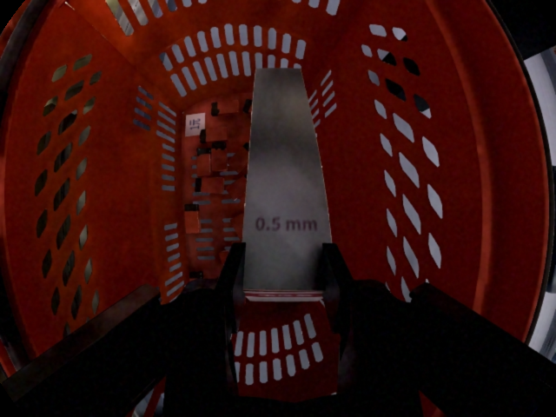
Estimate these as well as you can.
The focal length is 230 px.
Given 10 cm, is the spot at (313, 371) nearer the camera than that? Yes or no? no
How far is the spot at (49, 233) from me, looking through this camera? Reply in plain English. Around 10 cm.
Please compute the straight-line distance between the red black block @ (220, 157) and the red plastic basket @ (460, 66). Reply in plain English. About 30 cm, straight-line.
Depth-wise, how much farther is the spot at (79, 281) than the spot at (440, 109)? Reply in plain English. Around 3 cm, I think.
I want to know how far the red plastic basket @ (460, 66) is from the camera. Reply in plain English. It's roughly 7 cm from the lens.
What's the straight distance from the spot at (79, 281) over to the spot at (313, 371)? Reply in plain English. Somewhere around 25 cm.
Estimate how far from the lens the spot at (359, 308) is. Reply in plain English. It's 5 cm away.
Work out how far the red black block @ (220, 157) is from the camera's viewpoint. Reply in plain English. Approximately 31 cm.
